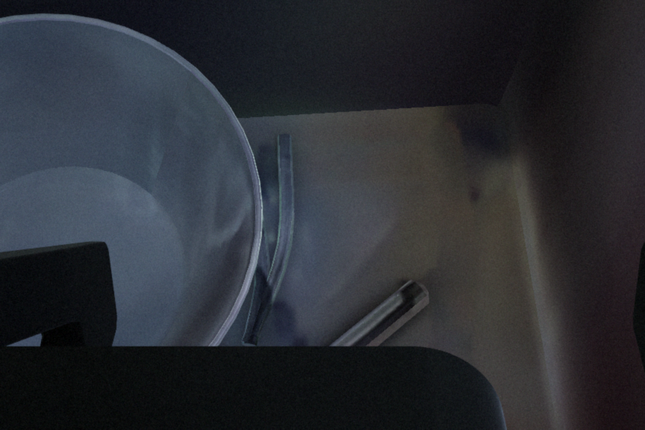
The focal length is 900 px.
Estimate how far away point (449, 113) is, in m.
0.657
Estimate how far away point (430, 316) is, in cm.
60.0
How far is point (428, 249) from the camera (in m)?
0.618
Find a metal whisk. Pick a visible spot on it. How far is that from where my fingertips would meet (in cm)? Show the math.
Where the fingertips would meet: pixel (374, 282), depth ≈ 13.6 cm
Metal whisk: pixel (392, 321), depth ≈ 57.6 cm
Forward = object depth − fingertip depth = 57.6 − 13.6 = 44.0 cm
Right of the fingertips ≈ 0.8 cm
Down from the fingertips ≈ 5.8 cm
Distance = √(forward² + right² + down²) = √(44.0² + 0.8² + 5.8²) = 44.4 cm
